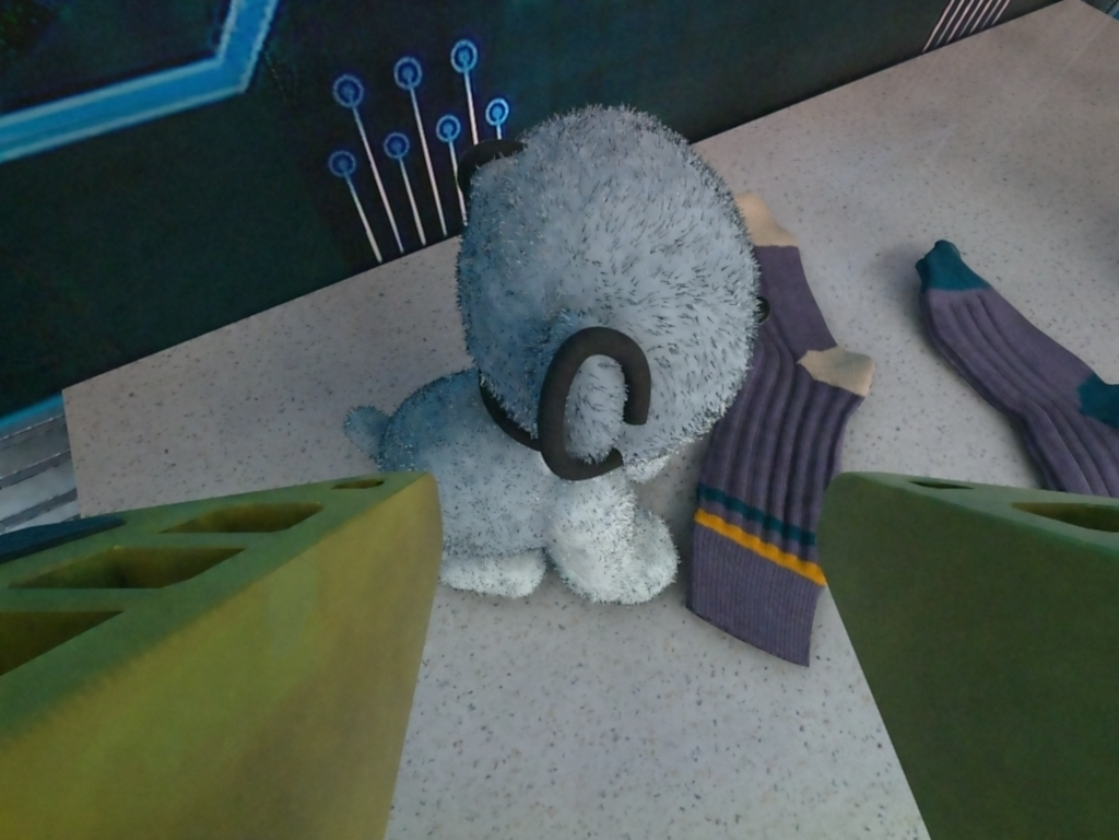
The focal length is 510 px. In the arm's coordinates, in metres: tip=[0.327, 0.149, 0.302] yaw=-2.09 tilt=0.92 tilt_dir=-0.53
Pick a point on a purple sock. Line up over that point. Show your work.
Purple sock: pixel (1048, 393)
Spot straight below the gripper: (571, 631)
Error right in the picture: about 0.319 m
Error up in the picture: about 0.145 m
Picture right, in the arm's axes = (cos(yaw), sin(yaw)) = (cos(-2.09), sin(-2.09)) = (-0.496, -0.868)
Picture up, in the arm's axes = (-sin(yaw), cos(yaw)) = (0.868, -0.496)
Move = error right * picture right + error up * picture up = 0.319 * (-0.496, -0.868) + 0.145 * (0.868, -0.496) = (-0.032, -0.349) m
Goal = tip + move = (0.327, 0.149) + (-0.032, -0.349) = (0.295, -0.200) m
Length of the move = sqrt((-0.032)^2 + (-0.349)^2) = 0.350 m
Lined up to begin with (within 0.02 m)? 0.350 >= 0.02, so no
